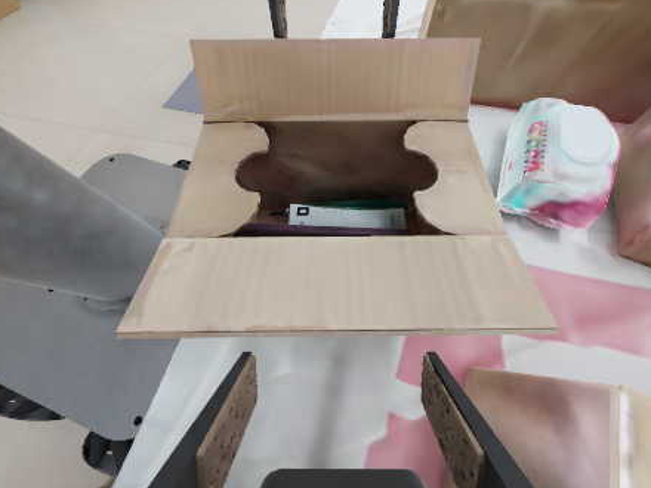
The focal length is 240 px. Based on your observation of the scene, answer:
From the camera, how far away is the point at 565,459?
11.8cm

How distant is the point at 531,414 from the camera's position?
0.147 m

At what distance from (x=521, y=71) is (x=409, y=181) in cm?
28.3

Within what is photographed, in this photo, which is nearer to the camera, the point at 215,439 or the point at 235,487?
the point at 215,439

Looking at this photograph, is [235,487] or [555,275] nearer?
[235,487]

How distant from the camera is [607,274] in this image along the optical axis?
0.265 metres

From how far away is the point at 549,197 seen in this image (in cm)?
25.5

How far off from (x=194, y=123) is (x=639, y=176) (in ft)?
4.506

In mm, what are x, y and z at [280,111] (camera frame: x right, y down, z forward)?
(-34, -104, 184)

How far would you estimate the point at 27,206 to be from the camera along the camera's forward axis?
28.6 cm

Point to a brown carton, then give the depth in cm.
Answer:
[274, 124], 19.1 cm

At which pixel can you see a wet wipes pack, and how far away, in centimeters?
(539, 185), 24.9 centimeters

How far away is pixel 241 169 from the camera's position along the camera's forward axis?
24.2 cm

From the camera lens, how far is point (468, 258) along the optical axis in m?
0.132

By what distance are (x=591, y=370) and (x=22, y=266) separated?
0.645 meters

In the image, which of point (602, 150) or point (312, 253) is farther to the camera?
point (602, 150)

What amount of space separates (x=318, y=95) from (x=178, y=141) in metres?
1.141

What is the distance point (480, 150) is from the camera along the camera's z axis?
0.347 meters

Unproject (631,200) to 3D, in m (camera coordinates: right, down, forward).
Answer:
(0.381, -0.055, 0.275)
